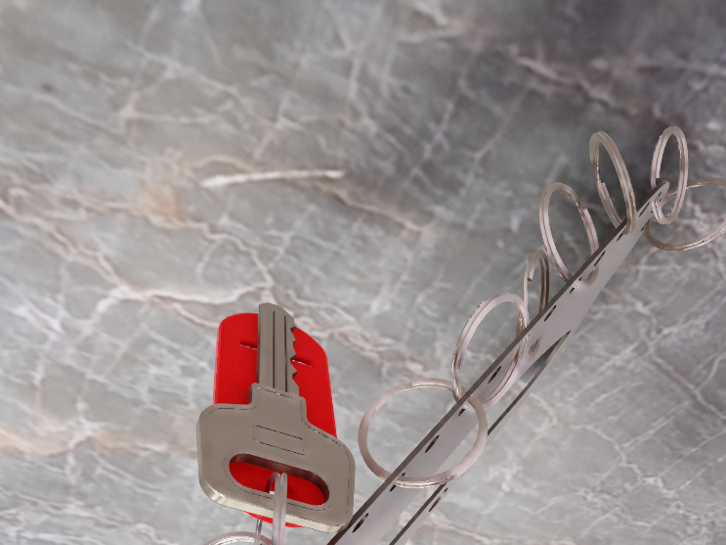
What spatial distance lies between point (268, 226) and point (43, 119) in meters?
0.058

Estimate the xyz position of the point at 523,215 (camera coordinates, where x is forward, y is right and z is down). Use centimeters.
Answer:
(21.0, 4.1, -1.5)

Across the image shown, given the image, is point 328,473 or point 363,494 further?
point 363,494

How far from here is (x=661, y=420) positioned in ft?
0.841

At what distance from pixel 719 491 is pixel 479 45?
18.5 cm

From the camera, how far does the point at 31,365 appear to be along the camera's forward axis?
212 mm

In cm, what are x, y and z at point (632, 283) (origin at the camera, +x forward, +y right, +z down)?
(22.6, 7.5, 0.3)

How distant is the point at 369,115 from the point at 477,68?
0.027m

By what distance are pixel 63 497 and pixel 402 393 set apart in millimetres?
111

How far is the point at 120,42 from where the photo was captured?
0.564ft

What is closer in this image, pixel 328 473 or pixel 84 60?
pixel 328 473

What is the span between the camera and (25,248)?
0.636 feet

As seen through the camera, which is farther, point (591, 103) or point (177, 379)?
point (177, 379)

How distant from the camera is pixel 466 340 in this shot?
139mm

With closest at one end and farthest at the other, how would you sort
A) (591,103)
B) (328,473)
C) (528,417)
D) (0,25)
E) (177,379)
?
(328,473) < (0,25) < (591,103) < (177,379) < (528,417)

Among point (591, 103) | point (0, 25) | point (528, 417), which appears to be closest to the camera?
point (0, 25)

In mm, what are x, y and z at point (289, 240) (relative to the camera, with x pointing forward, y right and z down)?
(203, -19, -8)

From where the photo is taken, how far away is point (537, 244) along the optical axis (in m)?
0.215

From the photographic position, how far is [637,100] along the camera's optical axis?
0.197 meters

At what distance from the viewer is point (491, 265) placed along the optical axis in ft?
0.710

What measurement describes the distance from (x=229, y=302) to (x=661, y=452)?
15.3cm

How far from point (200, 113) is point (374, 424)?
0.109 metres

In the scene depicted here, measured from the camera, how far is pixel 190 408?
8.97 inches
